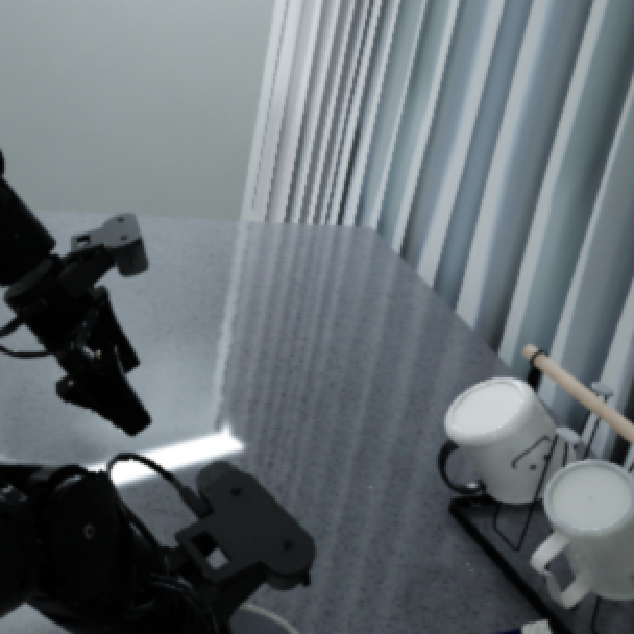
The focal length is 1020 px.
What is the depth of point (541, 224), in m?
1.358
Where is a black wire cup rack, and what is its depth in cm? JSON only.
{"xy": [534, 355], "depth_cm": 100.3}
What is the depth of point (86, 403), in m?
0.778
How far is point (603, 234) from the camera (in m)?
1.229
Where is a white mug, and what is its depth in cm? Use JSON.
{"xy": [591, 509], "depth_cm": 82.5}
